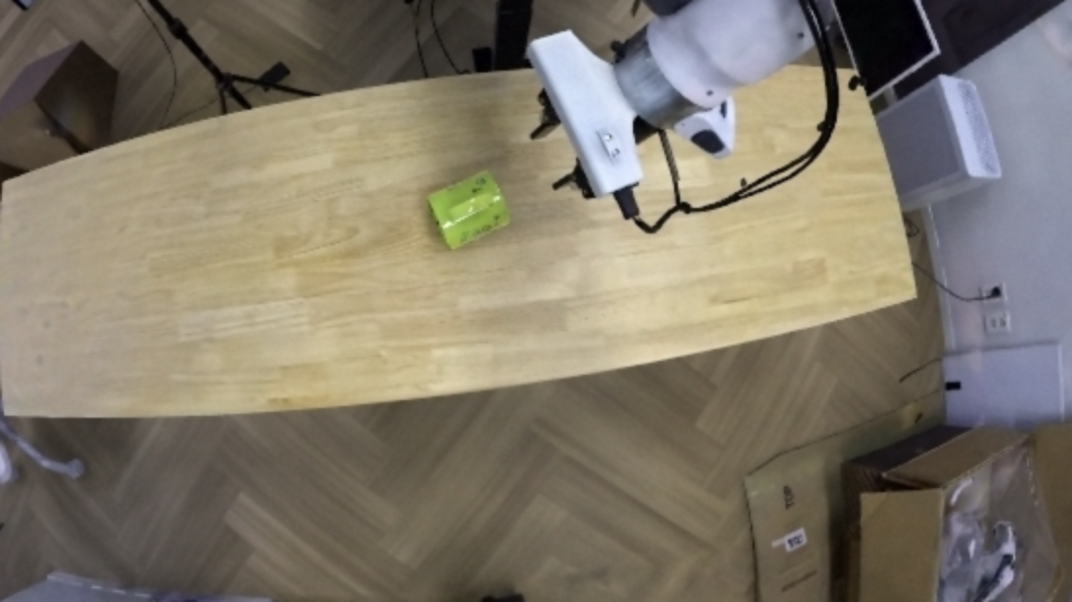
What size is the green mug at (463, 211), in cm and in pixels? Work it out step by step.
Actual size ≈ 9.7 cm
Endpoints: (437, 224), (501, 194)
Apparent size = √((501 - 437)² + (224 - 194)²) = 71 px
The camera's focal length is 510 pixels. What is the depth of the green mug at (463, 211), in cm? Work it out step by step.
Distance = focal length · actual size / apparent size = 510 · 9.7 / 71 = 69.7 cm
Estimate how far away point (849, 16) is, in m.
1.466
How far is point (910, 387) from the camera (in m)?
1.450
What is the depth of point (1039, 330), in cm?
100.0
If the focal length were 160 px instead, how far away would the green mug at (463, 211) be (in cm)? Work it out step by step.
Distance = focal length · actual size / apparent size = 160 · 9.7 / 71 = 21.9 cm
